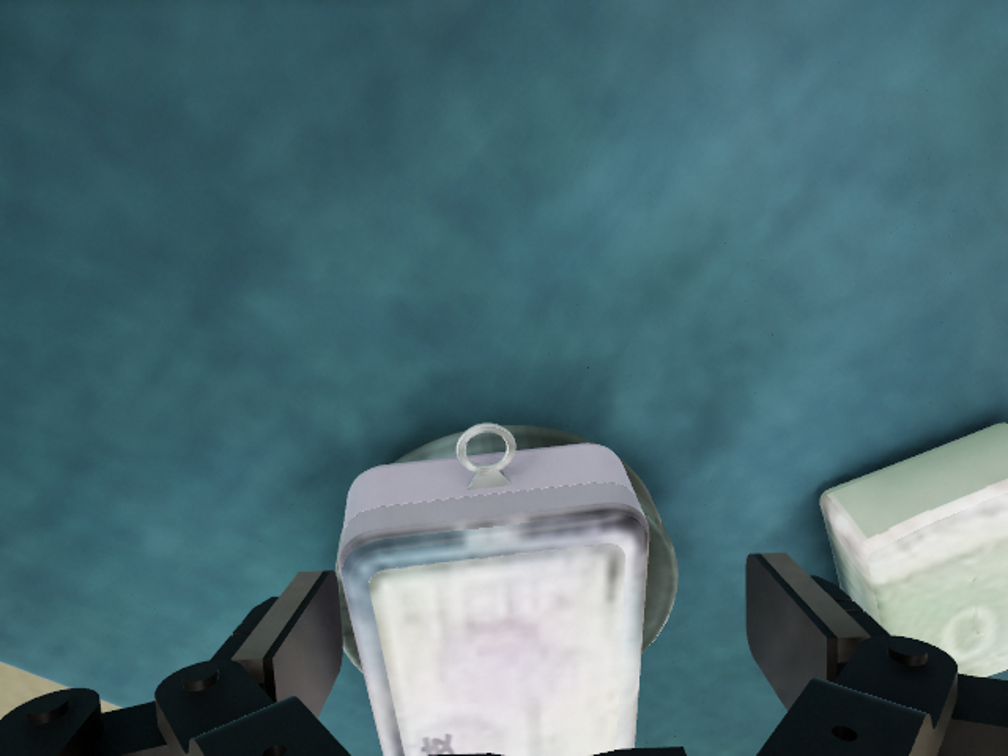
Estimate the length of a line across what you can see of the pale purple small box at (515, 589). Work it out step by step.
Actual size ~ 6.0 cm
Opposite edges: (343, 589), (645, 589)
Apparent size = 645 - 343 = 302 px
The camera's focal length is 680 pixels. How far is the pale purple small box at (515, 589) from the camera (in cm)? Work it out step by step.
Depth = focal length * actual size / apparent size = 680 * 6.0 / 302 = 13.5 cm
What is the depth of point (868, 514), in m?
0.174
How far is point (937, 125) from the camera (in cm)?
14.2
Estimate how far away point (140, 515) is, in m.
0.169
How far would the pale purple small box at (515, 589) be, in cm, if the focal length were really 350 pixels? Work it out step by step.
Depth = focal length * actual size / apparent size = 350 * 6.0 / 302 = 7.0 cm
